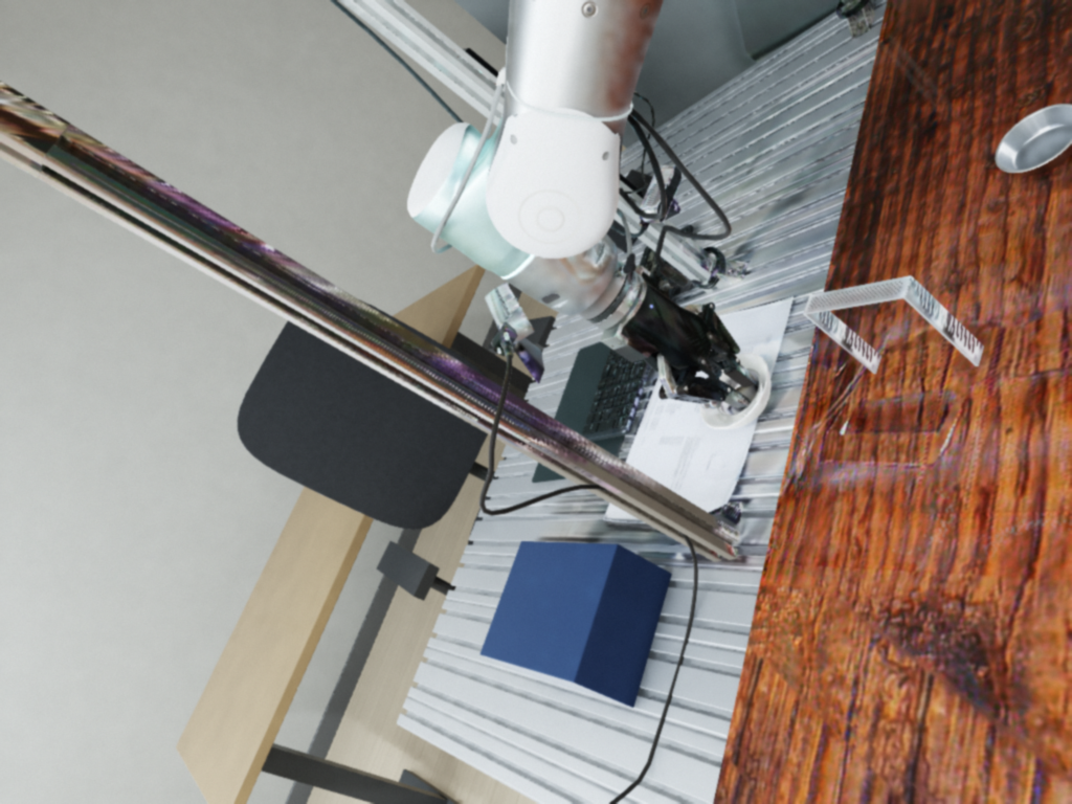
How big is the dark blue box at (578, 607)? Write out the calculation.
True size ≈ 15.8 cm
Endpoints: (555, 683), (599, 543)
Size in the image = √((599 - 555)² + (683 - 543)²) = 147 px
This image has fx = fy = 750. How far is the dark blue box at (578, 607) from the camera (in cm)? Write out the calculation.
Distance = focal length · true size / size in the image = 750 · 15.8 / 147 = 80.6 cm
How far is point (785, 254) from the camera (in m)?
0.98
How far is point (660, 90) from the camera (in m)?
1.46
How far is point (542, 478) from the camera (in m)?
1.19
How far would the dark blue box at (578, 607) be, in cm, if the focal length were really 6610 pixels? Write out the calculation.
Distance = focal length · true size / size in the image = 6610 · 15.8 / 147 = 710.5 cm
